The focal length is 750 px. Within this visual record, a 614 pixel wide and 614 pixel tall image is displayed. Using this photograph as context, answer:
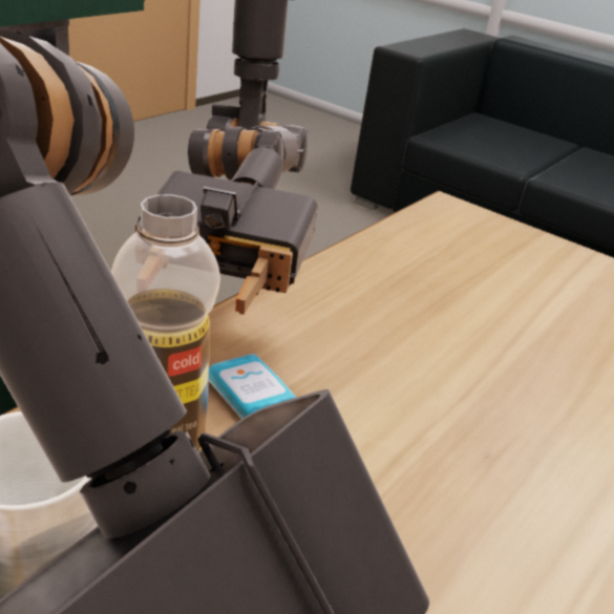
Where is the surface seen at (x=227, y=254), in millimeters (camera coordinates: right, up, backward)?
(-68, 45, -641)

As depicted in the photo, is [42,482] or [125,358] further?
[42,482]

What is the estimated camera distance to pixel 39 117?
9.06 inches

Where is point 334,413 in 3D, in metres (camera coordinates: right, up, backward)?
(0.009, -0.037, -0.259)

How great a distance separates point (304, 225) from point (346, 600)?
0.449 meters

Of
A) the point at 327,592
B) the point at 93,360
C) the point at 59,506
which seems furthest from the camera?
the point at 59,506

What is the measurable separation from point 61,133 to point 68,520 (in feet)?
0.954

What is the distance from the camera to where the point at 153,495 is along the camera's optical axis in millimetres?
211

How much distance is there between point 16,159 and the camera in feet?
0.681

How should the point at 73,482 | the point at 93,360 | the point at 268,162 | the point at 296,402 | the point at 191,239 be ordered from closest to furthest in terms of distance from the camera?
the point at 93,360 → the point at 296,402 → the point at 191,239 → the point at 73,482 → the point at 268,162

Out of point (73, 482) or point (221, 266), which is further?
point (221, 266)

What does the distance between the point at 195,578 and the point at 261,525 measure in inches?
1.11

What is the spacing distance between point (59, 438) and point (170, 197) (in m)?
0.307

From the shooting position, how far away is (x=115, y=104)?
0.921 ft

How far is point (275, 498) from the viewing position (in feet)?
0.754

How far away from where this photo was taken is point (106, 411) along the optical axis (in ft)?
0.673

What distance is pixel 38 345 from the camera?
0.202 metres

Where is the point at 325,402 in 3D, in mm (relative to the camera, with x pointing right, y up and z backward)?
(6, -33, -257)

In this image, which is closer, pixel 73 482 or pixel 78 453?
pixel 78 453

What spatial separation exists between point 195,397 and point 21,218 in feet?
1.133

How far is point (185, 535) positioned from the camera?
0.204 meters

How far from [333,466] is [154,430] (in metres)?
0.068

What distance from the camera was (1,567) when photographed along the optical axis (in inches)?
17.80
